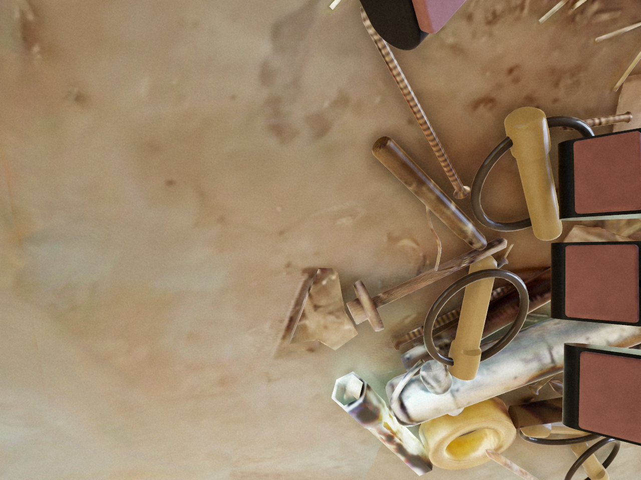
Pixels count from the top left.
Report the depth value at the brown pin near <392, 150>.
About 0.159 m
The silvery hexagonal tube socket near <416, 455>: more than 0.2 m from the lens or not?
Yes
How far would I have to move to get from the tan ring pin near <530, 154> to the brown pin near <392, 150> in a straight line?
About 0.045 m
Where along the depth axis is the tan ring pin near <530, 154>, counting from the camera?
About 0.161 m
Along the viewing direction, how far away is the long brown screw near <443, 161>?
About 0.169 m
